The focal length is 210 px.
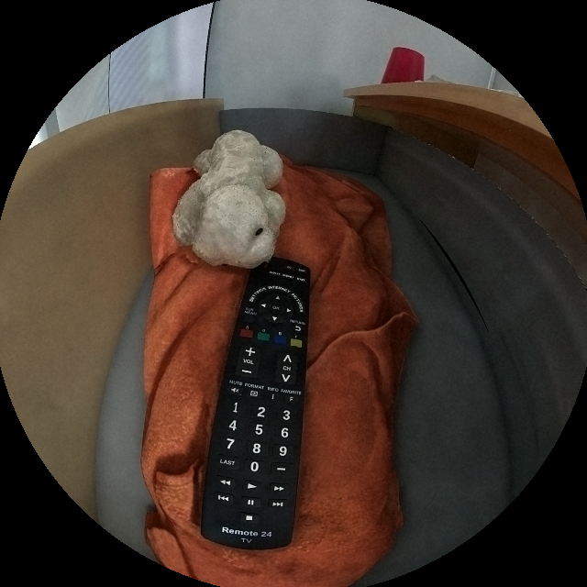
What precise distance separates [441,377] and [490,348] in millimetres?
92

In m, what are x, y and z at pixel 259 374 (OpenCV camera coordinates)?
(-0.020, 0.047, 0.113)

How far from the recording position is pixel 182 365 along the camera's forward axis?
0.370ft

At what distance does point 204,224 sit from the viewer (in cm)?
12.1

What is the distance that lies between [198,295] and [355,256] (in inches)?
5.89

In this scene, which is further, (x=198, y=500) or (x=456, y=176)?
(x=456, y=176)

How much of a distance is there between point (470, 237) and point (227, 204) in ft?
0.939

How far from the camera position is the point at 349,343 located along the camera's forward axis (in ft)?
0.494

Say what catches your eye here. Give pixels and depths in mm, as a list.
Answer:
- white plush toy (251, 219): 130 mm
- black tv remote (271, 413): 100 mm

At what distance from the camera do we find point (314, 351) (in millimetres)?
148

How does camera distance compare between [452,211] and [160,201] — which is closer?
[160,201]

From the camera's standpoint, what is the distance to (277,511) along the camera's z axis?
2.58 inches

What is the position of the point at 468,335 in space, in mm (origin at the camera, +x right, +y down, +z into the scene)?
(209, 50, 184)

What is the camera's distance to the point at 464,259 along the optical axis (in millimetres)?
212

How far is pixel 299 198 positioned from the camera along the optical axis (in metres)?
0.259

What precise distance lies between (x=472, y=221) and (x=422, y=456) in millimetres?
272

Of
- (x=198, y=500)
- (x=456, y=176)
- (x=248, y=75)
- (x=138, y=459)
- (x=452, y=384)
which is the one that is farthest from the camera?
(x=248, y=75)

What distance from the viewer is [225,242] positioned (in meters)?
0.126
